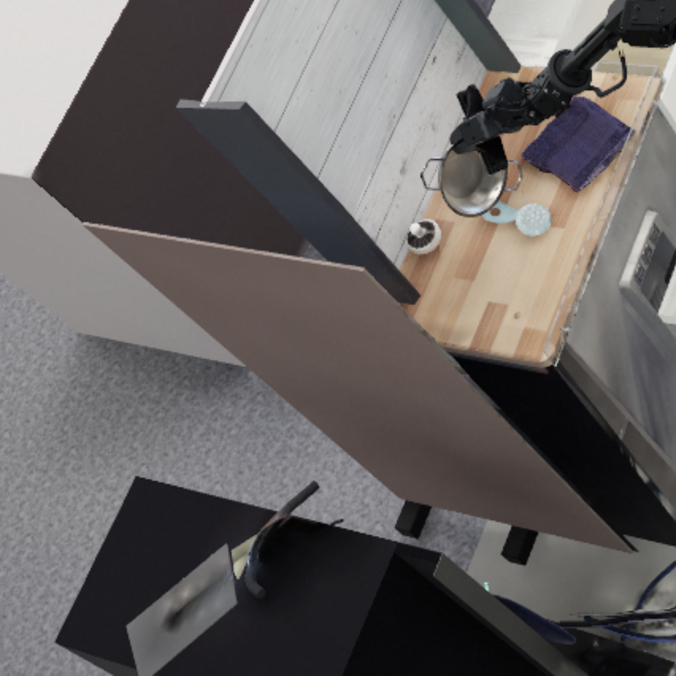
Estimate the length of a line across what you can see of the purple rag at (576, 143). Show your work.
True size ≈ 10.3 cm
Edge pixels: (555, 174), (601, 107)
Apparent size = √((601 − 555)² + (174 − 107)²) = 81 px
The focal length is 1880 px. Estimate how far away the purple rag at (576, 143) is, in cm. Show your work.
Depth = focal length × true size ÷ apparent size = 1880 × 10.3 ÷ 81 = 239.1 cm
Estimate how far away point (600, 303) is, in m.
2.27
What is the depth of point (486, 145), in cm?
212.9
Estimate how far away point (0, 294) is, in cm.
344.0
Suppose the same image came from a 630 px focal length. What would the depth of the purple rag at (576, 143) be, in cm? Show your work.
Depth = focal length × true size ÷ apparent size = 630 × 10.3 ÷ 81 = 80.1 cm
